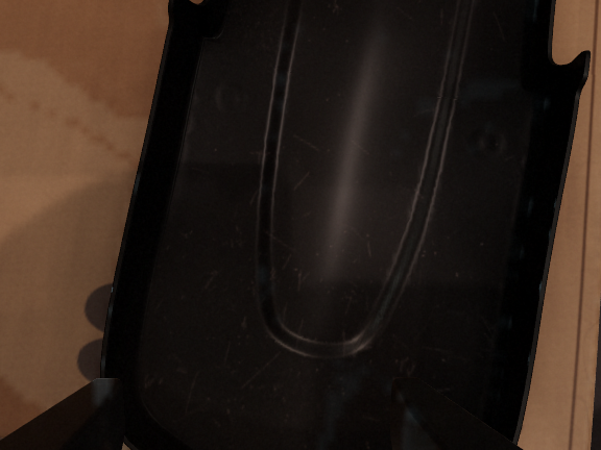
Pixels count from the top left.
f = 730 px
Prompt: how far apart the point at (222, 258) and the point at (464, 81)
(a) 11.8 cm (b) 7.2 cm
Response: a

Prompt: Could you figure out which of the point at (464, 81) and the point at (130, 400) is farther away?
(a) the point at (464, 81) (b) the point at (130, 400)
Response: a

Prompt: What's the distance from my viewpoint to the point at (292, 282)?
(a) 27.1 cm (b) 15.7 cm
Response: a

Prompt: Range to the point at (222, 258)?
(a) 14.3 cm (b) 26.9 cm
Response: b

Prompt: Estimate how far from the lens the point at (563, 51) is.
(a) 29.9 cm (b) 95.5 cm (c) 53.4 cm
Response: a

Prompt: How far away does the point at (322, 4) sit from the point where this was shot?
(a) 58.0 cm (b) 15.4 cm (c) 29.9 cm
Response: c

Prompt: Can you tell how far the point at (264, 278) is from the camera?
(a) 27.0 cm (b) 42.8 cm
Response: a

